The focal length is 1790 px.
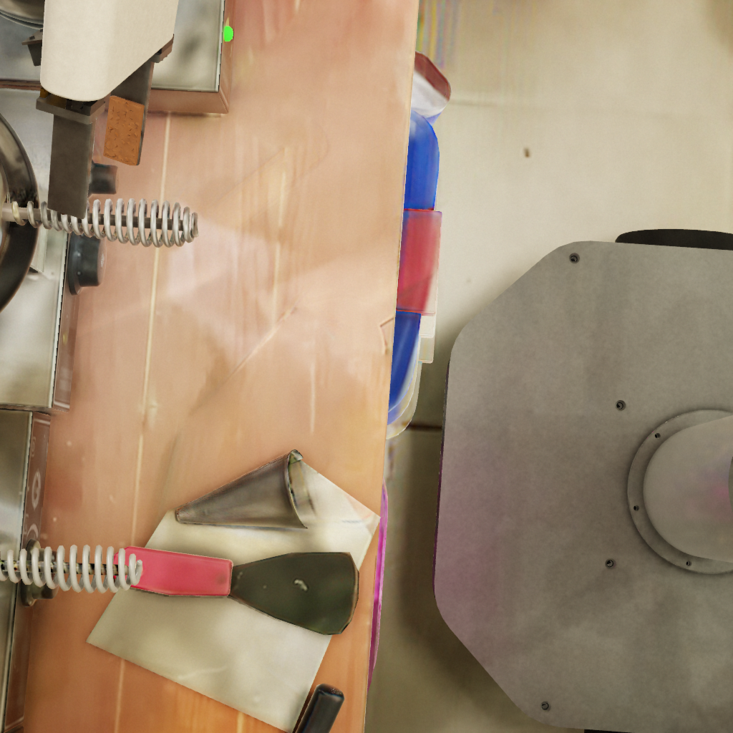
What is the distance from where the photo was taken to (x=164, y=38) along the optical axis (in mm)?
1227

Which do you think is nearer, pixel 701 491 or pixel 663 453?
pixel 701 491

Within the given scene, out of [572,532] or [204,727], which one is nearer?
[204,727]

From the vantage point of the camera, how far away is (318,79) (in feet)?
4.949

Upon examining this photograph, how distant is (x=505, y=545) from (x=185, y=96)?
0.864 meters

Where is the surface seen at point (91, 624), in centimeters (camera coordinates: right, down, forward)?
(-22.7, 21.3, 147.7)

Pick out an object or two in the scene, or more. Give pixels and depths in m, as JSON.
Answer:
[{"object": "spatula", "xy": [320, 605], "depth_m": 1.465}]

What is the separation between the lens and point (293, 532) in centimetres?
147.5

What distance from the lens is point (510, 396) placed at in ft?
6.971

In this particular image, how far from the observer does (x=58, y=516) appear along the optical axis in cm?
148.5

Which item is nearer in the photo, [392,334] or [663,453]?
[392,334]

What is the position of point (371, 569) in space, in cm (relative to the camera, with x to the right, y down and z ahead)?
(0.4, 16.7, 147.5)

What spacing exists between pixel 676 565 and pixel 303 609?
76.4 centimetres

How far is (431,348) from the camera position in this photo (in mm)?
2217

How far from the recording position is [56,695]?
1.473m

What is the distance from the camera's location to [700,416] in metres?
2.106

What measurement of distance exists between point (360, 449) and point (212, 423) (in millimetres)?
125

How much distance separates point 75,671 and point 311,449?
0.267 meters
